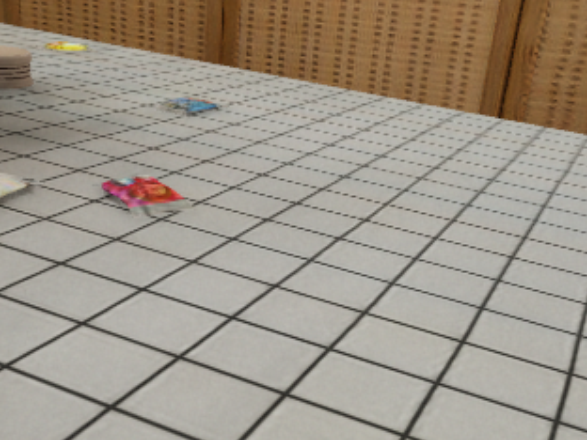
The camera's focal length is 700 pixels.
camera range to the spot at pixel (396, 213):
45.3 cm
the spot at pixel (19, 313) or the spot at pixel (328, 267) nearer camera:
the spot at pixel (19, 313)
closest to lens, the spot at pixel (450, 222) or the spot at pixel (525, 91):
the spot at pixel (450, 222)
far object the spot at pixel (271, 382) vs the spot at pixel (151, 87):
the spot at pixel (151, 87)
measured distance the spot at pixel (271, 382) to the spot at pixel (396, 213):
21.5 cm
